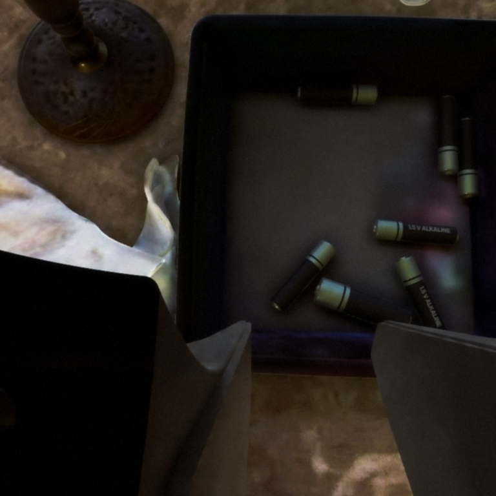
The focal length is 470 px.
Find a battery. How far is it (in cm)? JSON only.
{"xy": [343, 301], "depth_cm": 24.1}
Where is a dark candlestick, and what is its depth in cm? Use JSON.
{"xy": [60, 65], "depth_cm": 26.8}
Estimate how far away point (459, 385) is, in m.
0.069
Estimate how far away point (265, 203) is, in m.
0.263
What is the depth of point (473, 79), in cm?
26.0
